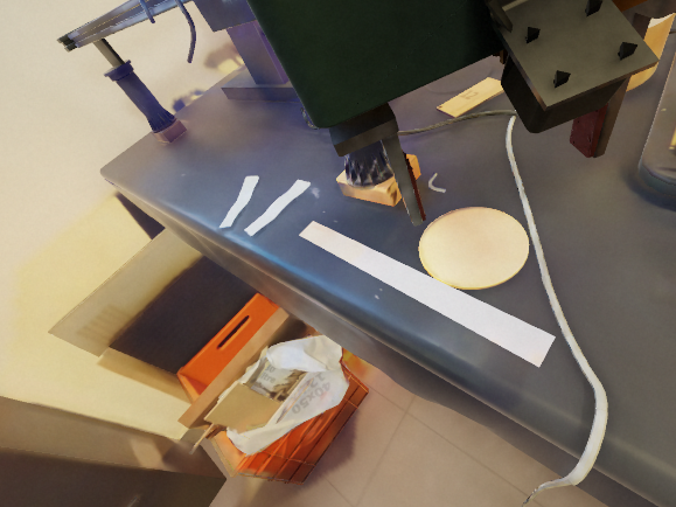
What is the true 3D distance from the wooden cylinder at pixel (467,264) to the wooden tag at pixel (481,88)? 23.6 centimetres
Compare the depth of the white cable at pixel (586,459) and the wooden cylinder at pixel (467,264); which is closer to the camera? The white cable
How far is the white plastic bag at pixel (235,415) from where the picture was taken? 63.1 centimetres
